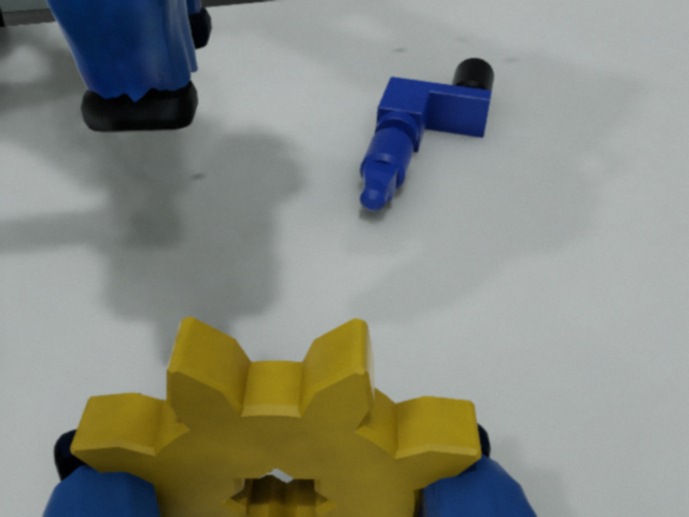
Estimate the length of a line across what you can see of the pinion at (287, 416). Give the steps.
Physical span ≈ 5.7 cm
Edges: (81, 416), (475, 416)
Apparent span = 475 - 81 = 394 px
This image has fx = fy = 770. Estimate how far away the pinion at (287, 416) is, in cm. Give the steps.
Distance = focal length × physical span / apparent span = 770 × 5.7 / 394 = 11.1 cm
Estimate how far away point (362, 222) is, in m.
0.243
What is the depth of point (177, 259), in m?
0.224
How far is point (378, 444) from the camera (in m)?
0.105
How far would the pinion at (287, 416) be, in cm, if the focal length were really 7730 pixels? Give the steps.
Distance = focal length × physical span / apparent span = 7730 × 5.7 / 394 = 111.8 cm
